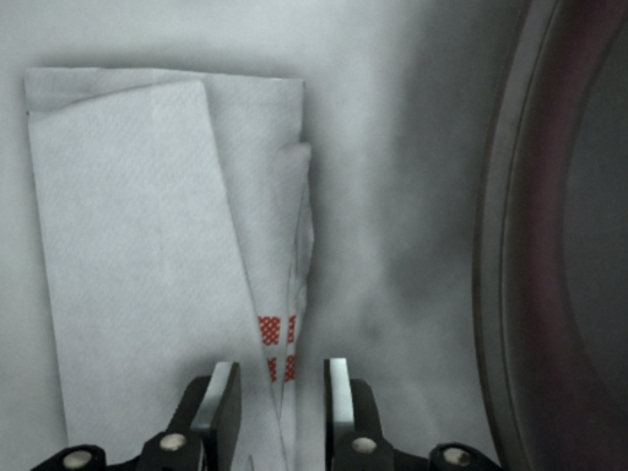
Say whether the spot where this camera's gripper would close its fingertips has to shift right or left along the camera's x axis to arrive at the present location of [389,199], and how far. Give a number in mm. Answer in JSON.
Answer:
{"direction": "right", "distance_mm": 34}

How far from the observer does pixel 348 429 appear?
0.115m

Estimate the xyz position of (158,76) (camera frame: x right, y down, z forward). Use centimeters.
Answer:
(-4.3, -4.4, 13.9)

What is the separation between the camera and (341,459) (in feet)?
0.335

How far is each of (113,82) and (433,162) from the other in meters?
0.098

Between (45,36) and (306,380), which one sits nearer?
(45,36)

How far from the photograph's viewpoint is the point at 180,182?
0.468ft

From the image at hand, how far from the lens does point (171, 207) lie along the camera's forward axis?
14.4 cm

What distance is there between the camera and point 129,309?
0.153 m

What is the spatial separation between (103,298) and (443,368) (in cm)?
11.4

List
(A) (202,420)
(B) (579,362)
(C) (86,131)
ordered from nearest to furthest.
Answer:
(A) (202,420), (C) (86,131), (B) (579,362)

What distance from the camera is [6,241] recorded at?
0.529ft

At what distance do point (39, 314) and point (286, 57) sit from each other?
0.117 m

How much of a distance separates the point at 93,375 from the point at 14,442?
0.046 metres

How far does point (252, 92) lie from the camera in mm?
145

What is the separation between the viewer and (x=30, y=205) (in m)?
0.159

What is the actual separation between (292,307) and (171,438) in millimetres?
63

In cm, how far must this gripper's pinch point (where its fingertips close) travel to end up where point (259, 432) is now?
2.8

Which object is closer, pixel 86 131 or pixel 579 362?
pixel 86 131

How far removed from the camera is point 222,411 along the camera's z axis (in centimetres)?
12.1

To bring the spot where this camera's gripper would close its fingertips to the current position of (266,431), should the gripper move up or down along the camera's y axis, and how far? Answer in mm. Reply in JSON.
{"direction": "down", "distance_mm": 20}

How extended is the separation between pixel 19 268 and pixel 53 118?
2.06 inches

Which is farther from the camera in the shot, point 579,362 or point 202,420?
point 579,362

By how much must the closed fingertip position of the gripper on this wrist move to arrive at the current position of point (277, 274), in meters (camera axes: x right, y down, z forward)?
(-0.002, -0.034, 0.006)

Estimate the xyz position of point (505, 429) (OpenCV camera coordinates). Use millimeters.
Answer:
(43, 43, 111)

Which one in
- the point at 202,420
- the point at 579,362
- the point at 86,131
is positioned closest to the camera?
the point at 202,420

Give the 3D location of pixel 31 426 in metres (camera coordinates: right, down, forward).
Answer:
(-0.099, 0.067, 0.175)
